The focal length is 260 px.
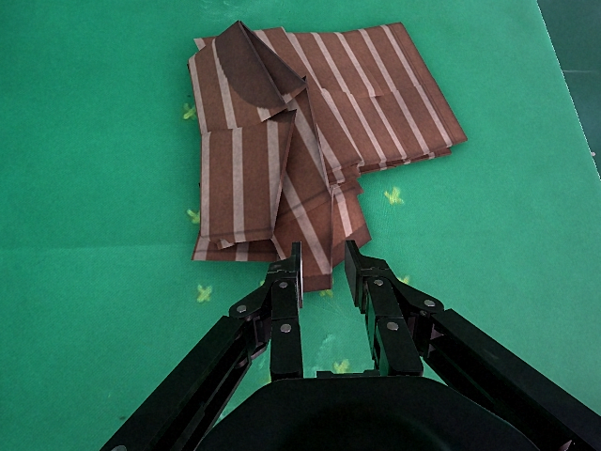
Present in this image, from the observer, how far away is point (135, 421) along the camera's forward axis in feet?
0.211

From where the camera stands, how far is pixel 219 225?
0.556ft

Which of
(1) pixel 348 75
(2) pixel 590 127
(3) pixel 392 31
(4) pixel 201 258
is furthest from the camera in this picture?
(2) pixel 590 127

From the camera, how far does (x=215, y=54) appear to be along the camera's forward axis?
7.51 inches

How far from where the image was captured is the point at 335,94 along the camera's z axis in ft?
0.714

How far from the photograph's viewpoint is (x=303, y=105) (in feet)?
0.547

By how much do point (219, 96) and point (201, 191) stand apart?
7.0cm

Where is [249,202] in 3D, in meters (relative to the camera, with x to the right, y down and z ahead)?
(-0.033, -0.015, 0.165)

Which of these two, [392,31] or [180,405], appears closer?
[180,405]

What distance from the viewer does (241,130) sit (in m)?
0.175

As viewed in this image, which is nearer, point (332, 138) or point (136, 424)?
point (136, 424)

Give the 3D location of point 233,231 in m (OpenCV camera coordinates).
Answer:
(-0.043, 0.004, 0.165)

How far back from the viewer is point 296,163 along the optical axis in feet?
0.541

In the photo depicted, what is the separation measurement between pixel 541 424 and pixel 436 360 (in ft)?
0.106

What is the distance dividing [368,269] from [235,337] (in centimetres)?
6.9

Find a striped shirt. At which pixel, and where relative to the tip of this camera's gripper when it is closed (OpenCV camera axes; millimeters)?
(282, 154), offset (-26, -63, -3)

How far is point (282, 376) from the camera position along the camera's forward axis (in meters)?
0.075

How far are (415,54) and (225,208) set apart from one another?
0.803 ft
